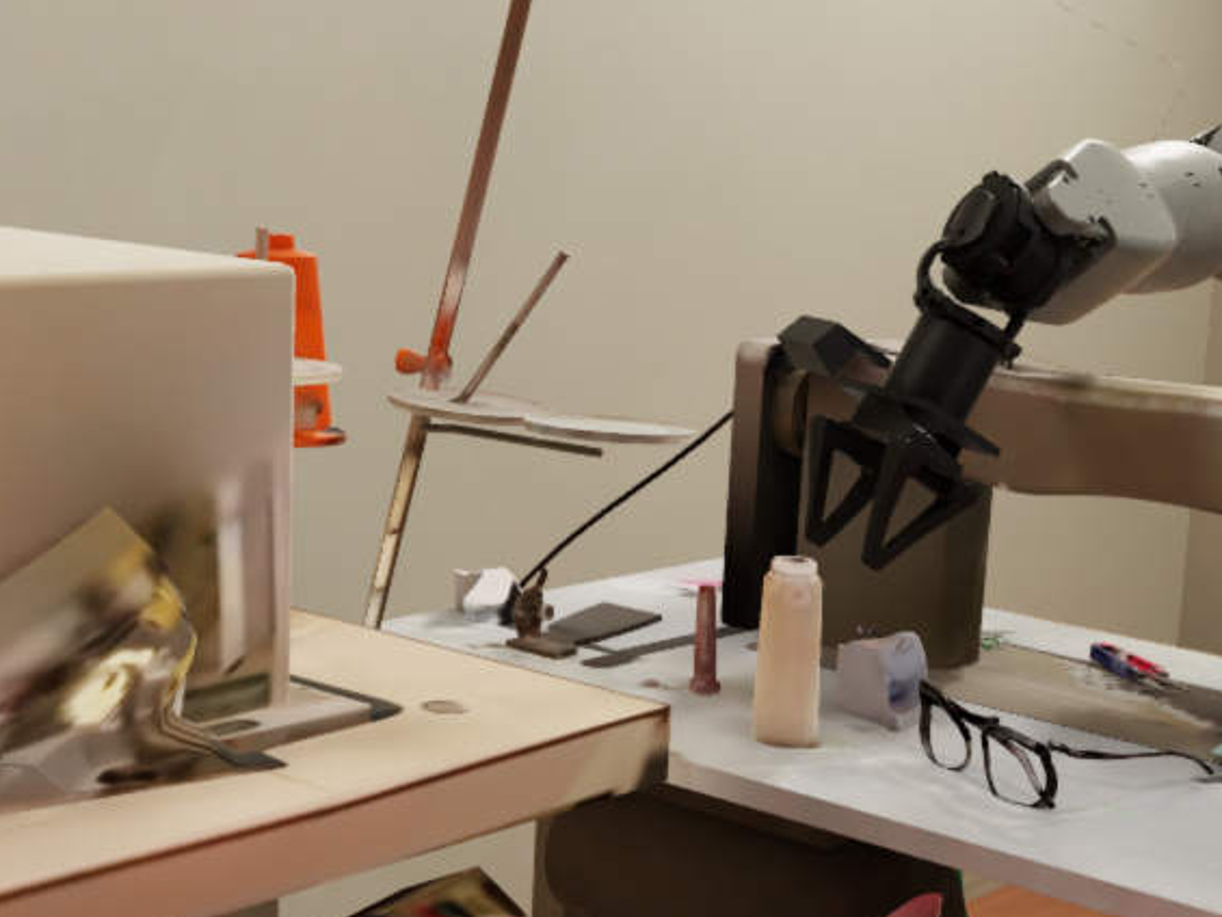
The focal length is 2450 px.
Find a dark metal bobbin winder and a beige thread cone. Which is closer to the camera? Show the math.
Dark metal bobbin winder: pixel (561, 643), depth ≈ 173.1 cm
Beige thread cone: pixel (797, 576), depth ≈ 149.7 cm
Comparison: 149.7 < 173.1
Closer: beige thread cone
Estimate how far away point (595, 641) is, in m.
1.759
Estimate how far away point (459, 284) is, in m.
1.638
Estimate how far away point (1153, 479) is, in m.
1.590
